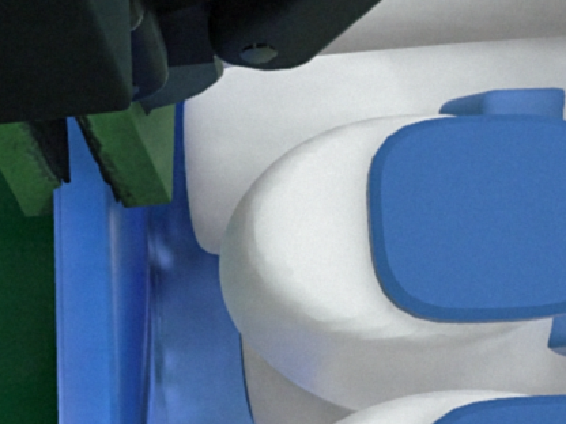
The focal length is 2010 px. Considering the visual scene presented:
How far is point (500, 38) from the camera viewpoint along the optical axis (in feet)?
1.08

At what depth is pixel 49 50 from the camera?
0.514 feet

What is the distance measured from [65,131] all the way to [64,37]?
13.2 cm

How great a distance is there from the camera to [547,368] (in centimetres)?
27.9

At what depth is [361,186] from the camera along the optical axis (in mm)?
204

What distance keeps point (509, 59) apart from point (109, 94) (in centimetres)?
15.2

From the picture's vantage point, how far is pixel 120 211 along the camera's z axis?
296mm

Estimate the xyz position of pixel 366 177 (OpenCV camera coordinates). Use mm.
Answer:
(8, -4, 204)

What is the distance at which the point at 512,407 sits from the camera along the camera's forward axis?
0.630 feet

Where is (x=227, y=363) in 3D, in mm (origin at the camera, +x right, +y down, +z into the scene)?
(-9, 25, 336)

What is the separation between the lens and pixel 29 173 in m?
0.28

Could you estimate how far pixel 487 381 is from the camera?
0.26 meters

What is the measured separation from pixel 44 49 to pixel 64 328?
12.4 centimetres

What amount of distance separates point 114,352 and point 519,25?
93 millimetres

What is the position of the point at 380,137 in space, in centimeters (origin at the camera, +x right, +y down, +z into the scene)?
(1.0, -0.8, 20.5)

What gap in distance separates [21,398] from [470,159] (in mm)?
161

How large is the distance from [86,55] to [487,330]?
0.06 meters

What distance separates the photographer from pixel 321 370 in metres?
0.22
